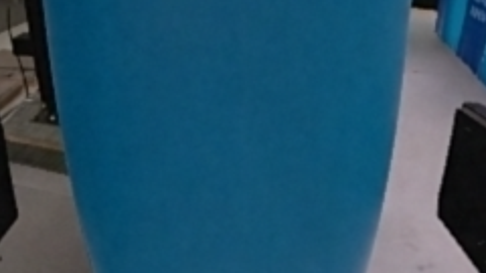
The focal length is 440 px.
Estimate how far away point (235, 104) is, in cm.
3.6
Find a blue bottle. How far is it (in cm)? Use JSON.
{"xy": [201, 83], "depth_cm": 3.6}
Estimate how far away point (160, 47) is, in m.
0.03
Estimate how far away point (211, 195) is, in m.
0.04
